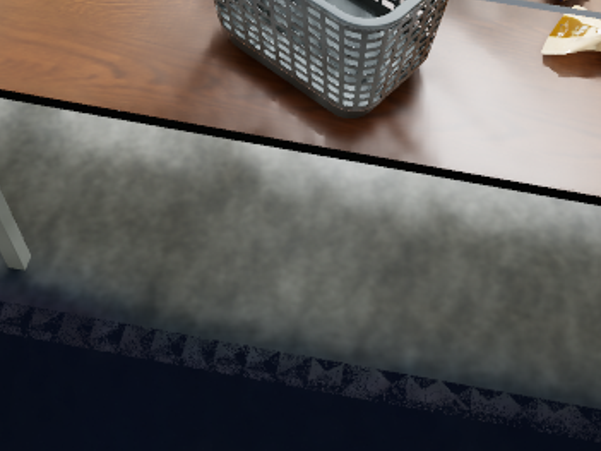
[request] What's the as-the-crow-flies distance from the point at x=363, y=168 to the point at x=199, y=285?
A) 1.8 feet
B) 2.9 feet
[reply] A
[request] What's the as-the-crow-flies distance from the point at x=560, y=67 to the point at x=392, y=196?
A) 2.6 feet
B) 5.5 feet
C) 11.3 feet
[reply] A
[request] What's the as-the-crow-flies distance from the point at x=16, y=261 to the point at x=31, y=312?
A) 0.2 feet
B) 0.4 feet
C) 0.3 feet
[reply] B
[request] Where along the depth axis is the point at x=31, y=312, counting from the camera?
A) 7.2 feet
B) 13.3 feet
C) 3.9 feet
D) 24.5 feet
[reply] A
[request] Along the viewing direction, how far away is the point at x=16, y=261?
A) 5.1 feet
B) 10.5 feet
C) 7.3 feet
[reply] C
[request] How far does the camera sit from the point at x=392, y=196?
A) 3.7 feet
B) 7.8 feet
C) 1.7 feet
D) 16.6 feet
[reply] B
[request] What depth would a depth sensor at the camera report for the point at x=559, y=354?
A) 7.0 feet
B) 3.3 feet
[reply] A
